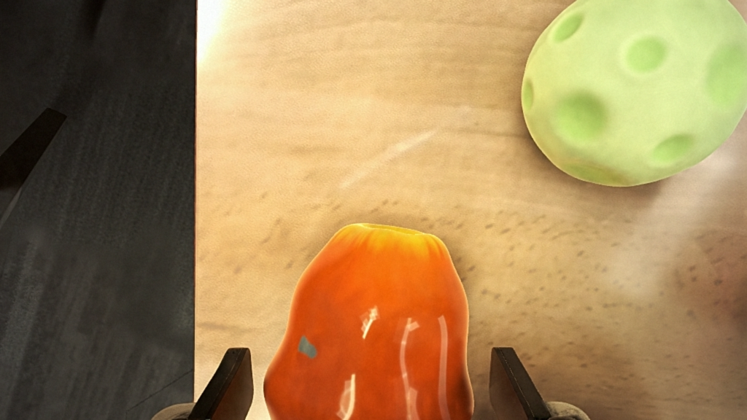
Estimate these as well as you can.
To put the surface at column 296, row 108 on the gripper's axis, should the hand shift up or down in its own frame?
up
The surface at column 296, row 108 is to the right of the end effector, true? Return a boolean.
false
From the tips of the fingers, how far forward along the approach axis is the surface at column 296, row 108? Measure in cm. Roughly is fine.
3 cm
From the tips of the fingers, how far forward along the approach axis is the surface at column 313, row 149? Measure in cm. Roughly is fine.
3 cm
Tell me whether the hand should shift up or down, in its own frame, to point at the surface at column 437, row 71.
up
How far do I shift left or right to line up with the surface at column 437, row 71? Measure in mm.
27 mm right
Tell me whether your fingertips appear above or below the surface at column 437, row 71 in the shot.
below
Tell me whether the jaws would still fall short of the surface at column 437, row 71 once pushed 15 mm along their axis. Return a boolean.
true
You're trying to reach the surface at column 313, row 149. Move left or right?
left
